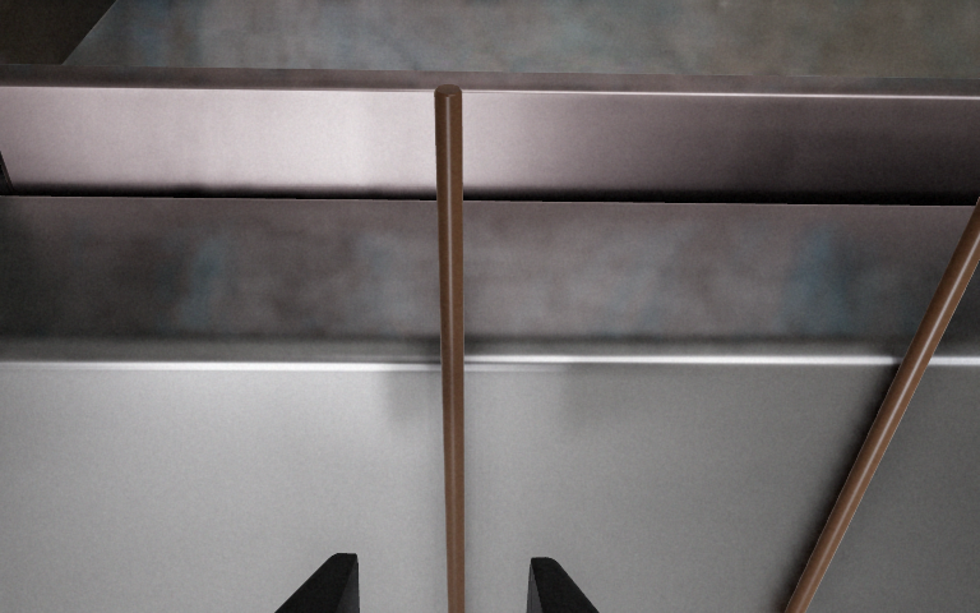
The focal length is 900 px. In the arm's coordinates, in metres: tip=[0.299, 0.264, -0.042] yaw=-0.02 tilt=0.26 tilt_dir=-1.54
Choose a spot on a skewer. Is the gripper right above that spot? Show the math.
Skewer: at (448, 184)
Where the gripper would land: (447, 472)
Offset right in the picture ≈ -0.001 m
Offset up in the picture ≈ 0.047 m
Picture right, in the arm's axes = (cos(yaw), sin(yaw)) = (cos(-0.02), sin(-0.02)) = (1.000, -0.020)
Picture up, in the arm's axes = (-sin(yaw), cos(yaw)) = (0.020, 1.000)
Move = offset right × picture right + offset up × picture up = -0.001 × (1.000, -0.020) + 0.047 × (0.020, 1.000) = (0.000, 0.047) m
Goal = tip + move = (0.299, 0.264) + (0.000, 0.047) = (0.299, 0.311) m
Length of the move = √(0.000² + 0.047²) = 0.047 m
Lined up (within 0.02 m)? 0.047 ≥ 0.02, so no
